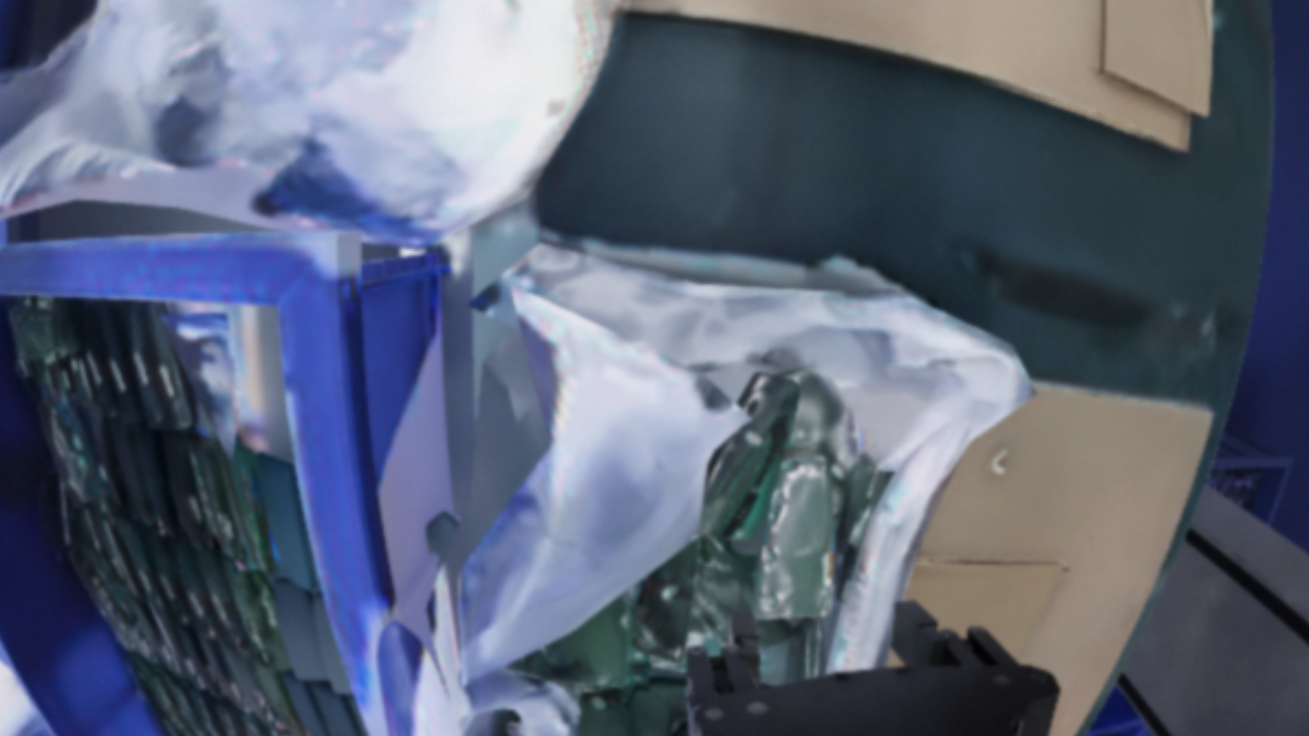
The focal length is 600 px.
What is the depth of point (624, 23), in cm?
23.3
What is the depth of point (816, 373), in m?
0.25
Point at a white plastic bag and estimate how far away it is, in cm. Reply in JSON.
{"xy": [637, 437], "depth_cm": 20.4}
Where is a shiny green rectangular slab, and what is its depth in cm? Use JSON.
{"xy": [794, 554], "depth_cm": 25.2}
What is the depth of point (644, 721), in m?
0.29
